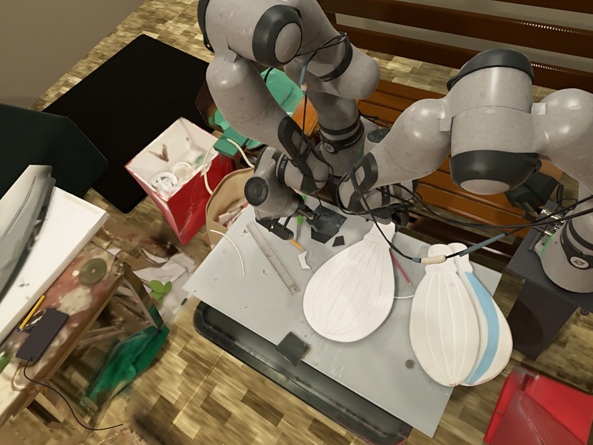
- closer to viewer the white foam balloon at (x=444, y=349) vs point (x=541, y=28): the white foam balloon at (x=444, y=349)
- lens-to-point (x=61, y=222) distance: 5.4 ft
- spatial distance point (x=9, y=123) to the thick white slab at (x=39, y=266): 3.6 ft
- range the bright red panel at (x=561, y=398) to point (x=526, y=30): 3.9 ft
